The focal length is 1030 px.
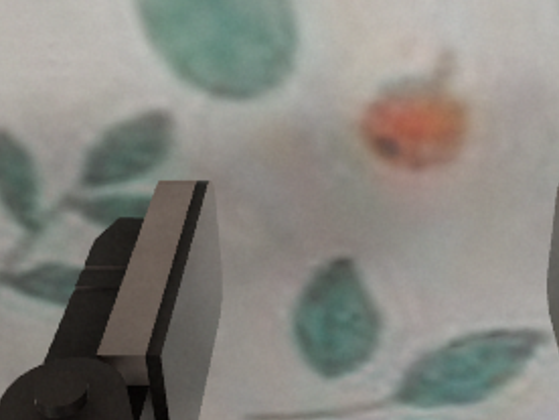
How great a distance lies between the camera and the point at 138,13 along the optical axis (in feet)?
0.65

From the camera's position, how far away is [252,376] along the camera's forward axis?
9.71 inches

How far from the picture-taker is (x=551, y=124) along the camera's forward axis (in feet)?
0.66

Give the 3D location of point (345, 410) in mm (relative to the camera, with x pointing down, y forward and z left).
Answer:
(48, 249, -16)

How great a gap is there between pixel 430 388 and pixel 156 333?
0.14 metres

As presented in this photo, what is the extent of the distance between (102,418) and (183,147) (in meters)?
0.12

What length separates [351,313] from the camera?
23.3cm

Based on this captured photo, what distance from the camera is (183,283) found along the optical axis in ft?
0.39

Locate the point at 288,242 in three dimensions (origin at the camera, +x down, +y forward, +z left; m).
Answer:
(0.007, 0.224, -0.002)

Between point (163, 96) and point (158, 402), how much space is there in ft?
0.35

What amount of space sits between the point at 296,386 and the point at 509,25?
0.10 meters

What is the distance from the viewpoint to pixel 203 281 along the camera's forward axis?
0.433 feet

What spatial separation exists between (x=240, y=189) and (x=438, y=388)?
0.228ft

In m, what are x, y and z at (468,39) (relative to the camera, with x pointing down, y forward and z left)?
(-0.033, 0.193, -0.036)

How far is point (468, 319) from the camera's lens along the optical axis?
0.755ft

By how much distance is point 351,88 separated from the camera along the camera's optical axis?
202mm

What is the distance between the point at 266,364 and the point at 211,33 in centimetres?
8.4

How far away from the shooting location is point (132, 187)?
0.22 metres
